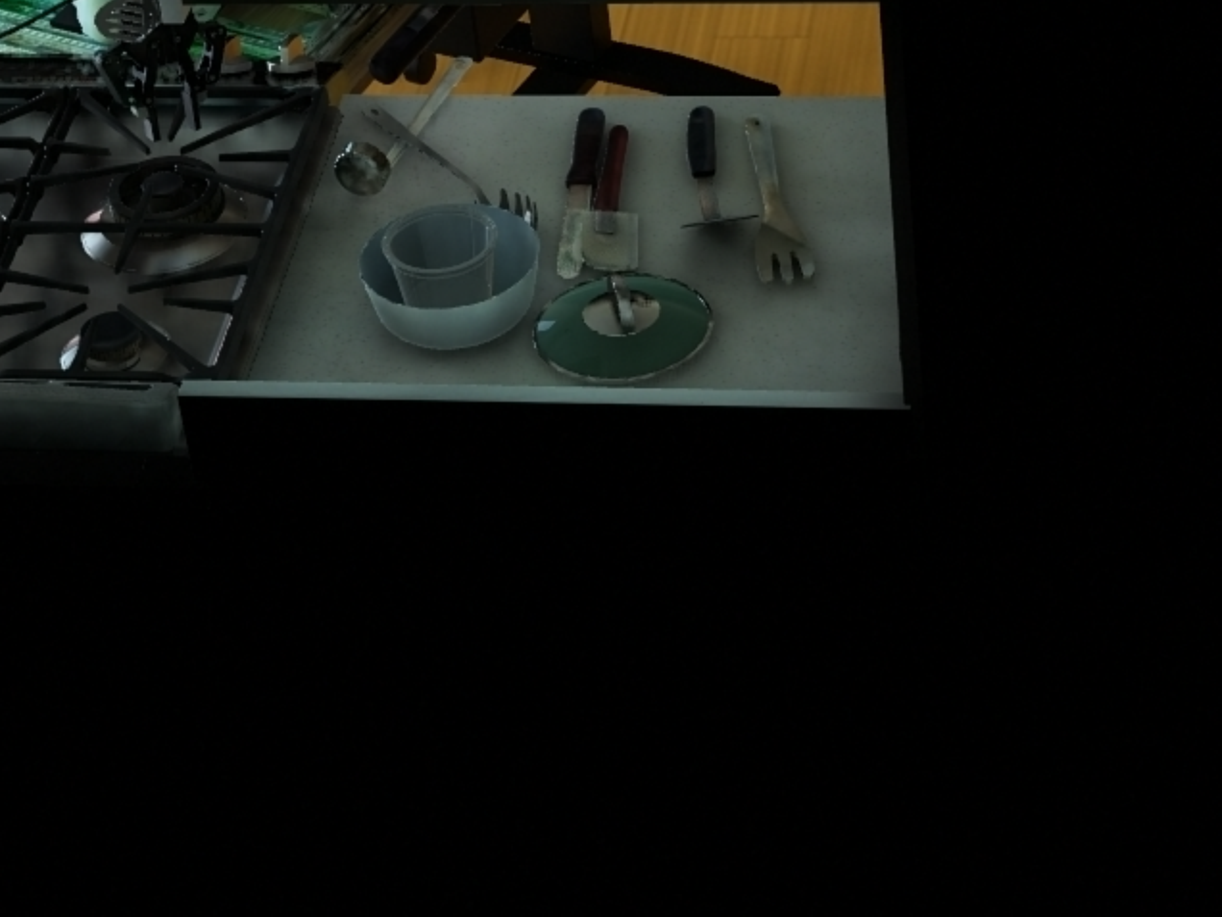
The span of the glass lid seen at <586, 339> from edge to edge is 0.11 meters.
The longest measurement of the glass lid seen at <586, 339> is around 0.17 meters.
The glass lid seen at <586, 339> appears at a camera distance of 3.92 meters.
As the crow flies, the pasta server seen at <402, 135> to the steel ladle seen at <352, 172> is 0.11 meters.
